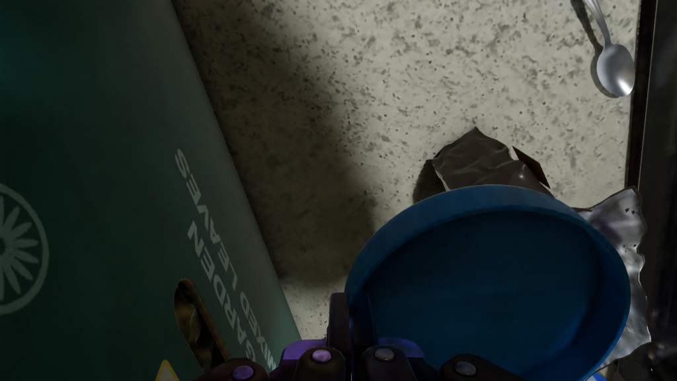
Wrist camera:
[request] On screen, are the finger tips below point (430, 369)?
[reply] no
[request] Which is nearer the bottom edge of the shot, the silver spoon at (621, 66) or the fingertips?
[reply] the fingertips
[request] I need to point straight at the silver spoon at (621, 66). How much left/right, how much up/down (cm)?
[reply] right 25.3 and up 11.5
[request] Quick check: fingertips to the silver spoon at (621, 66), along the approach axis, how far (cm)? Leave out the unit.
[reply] 24.4
